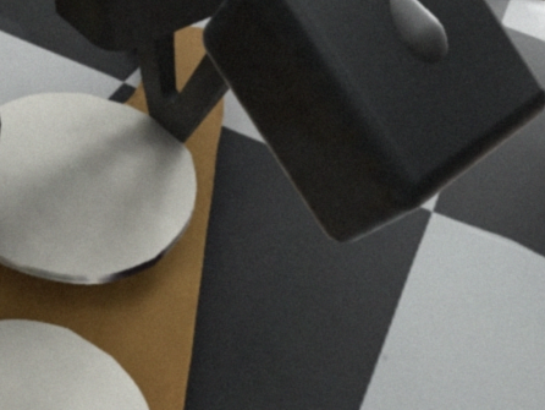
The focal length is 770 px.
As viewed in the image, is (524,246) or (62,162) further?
(524,246)

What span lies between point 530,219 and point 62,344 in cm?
17.4

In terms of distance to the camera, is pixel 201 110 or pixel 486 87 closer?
pixel 486 87

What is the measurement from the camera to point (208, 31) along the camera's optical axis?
0.119m

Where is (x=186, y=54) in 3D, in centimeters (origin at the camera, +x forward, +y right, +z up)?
(31.0, -3.5, 6.0)

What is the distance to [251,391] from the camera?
218 millimetres

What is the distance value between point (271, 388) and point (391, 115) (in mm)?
131

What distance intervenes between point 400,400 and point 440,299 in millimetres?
42

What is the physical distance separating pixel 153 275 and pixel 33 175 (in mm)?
46

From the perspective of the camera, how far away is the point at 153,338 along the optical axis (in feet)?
0.719

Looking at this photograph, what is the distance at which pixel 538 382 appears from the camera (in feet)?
0.775

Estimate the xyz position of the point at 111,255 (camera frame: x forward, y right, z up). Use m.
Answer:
(0.213, -0.044, -0.014)

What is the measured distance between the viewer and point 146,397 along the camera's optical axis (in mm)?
206

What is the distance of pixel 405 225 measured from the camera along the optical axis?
0.892ft

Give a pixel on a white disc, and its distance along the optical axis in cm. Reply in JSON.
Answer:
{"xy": [55, 184], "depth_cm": 22.7}

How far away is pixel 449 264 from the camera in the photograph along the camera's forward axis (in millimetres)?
263

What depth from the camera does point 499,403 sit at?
0.229 m

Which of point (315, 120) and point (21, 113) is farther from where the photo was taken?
point (21, 113)
